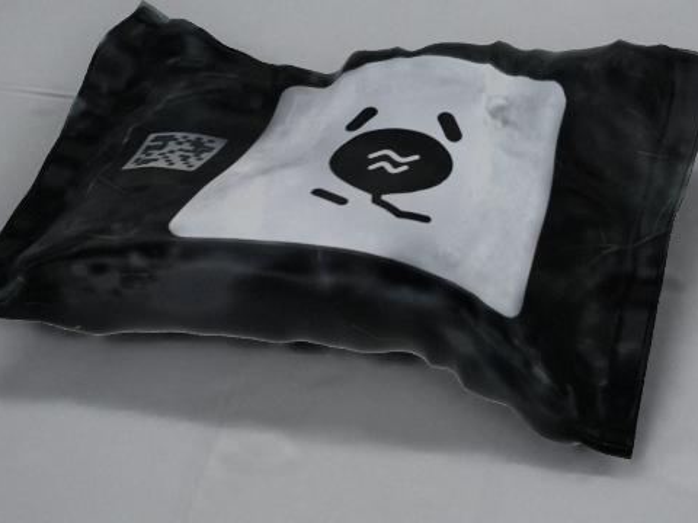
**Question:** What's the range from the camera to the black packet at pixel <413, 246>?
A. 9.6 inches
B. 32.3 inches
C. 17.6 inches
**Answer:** C

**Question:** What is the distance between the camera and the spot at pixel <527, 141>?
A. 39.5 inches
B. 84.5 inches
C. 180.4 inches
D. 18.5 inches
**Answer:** D

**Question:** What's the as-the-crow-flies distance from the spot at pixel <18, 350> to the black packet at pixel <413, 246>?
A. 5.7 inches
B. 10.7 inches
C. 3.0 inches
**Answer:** C

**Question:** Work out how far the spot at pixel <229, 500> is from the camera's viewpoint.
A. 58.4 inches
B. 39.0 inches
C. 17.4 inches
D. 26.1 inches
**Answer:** C

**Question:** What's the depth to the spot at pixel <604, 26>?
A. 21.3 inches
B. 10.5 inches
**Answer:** A

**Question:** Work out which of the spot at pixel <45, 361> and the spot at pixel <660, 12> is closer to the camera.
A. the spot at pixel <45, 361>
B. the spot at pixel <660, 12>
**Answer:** A

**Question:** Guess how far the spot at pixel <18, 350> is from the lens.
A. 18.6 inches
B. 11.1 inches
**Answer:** A

